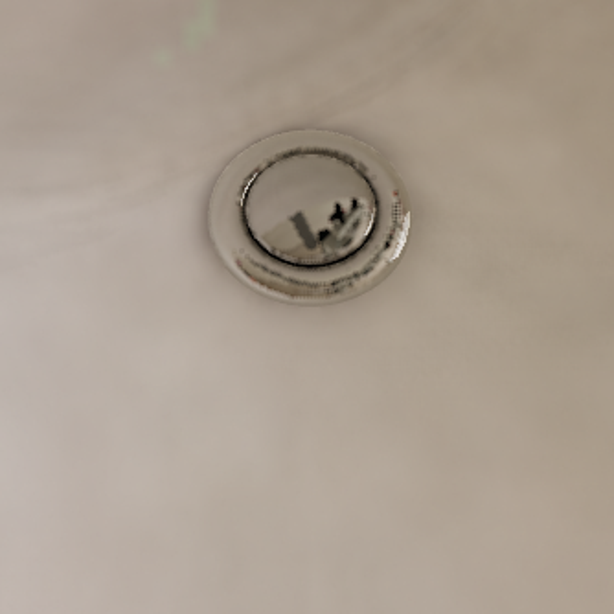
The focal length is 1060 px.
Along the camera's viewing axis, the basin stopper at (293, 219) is 27 cm out.
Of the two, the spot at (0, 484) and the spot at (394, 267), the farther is the spot at (394, 267).
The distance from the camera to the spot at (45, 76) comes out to 26 cm.
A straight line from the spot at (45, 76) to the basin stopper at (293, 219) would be 7 cm long.
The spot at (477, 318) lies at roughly 26 cm from the camera.
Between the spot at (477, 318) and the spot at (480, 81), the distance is 7 cm.
